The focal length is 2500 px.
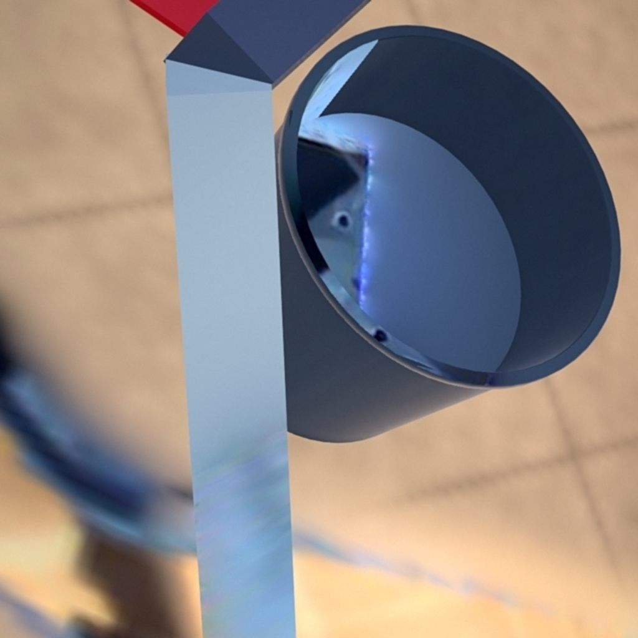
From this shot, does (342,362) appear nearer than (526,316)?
Yes

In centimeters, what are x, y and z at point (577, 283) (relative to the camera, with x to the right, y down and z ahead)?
(20.5, -2.8, 197.3)

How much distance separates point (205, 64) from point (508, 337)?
20.91 inches

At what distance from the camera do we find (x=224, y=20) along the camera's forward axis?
1.542 m

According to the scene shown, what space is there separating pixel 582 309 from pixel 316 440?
0.248 meters

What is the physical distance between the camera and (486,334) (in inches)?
78.83

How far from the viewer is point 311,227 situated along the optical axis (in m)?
1.958

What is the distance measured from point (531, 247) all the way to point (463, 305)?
8.0 cm

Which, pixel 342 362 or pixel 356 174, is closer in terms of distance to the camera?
pixel 342 362

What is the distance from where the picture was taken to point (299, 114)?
185.2 cm

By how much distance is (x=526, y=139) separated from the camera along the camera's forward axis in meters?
2.010

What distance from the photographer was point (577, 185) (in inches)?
78.35

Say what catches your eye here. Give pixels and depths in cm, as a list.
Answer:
- dark blue bucket (405, 262): 199.0 cm

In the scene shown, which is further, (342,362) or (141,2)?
(141,2)

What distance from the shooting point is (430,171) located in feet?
6.688

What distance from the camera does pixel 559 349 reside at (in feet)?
6.254

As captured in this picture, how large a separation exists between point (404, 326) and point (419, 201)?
4.56 inches

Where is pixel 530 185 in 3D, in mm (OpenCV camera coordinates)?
(172, -108, 2026)
